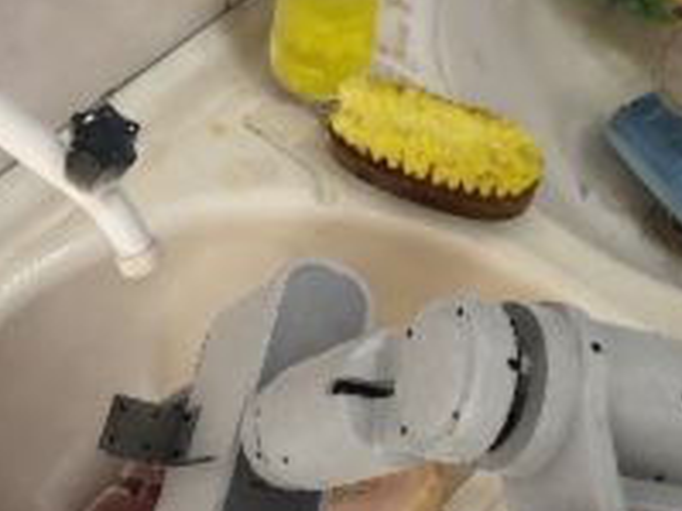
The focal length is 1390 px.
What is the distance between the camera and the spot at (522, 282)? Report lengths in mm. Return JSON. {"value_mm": 775}
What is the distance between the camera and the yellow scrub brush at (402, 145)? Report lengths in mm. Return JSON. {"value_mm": 770}
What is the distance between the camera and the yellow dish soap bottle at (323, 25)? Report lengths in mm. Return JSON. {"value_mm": 775}
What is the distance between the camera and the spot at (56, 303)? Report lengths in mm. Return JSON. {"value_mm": 754}
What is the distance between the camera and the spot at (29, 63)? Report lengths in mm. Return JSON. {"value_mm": 695}
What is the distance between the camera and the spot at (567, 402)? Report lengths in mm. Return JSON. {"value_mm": 463}
